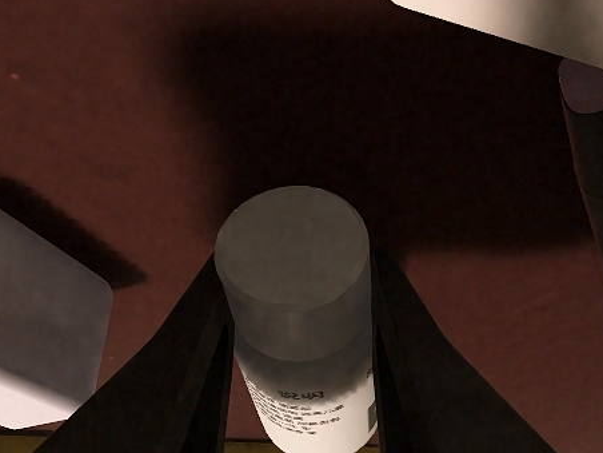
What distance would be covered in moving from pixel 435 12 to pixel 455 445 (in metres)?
0.05

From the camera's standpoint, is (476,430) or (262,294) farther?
(262,294)

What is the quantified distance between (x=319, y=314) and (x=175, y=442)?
0.116 ft

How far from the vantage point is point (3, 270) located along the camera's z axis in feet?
0.43

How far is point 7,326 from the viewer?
0.13 meters

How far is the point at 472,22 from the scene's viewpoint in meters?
0.07

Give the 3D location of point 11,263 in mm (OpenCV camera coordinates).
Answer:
(-61, 8, 135)

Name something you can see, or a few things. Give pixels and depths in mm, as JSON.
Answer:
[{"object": "pill bottle", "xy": [320, 365], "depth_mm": 127}]

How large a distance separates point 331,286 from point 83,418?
4.6 centimetres

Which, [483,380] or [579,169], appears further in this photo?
[579,169]

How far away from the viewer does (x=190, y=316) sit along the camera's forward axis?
104 millimetres

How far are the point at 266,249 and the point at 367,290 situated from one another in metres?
0.02

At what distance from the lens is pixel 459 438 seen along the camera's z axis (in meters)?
0.08

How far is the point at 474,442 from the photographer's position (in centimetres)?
7.7

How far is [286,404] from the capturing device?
0.449 ft

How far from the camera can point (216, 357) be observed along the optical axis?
123 mm

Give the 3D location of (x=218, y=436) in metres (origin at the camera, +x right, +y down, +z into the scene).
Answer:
(-0.015, 0.039, 0.118)
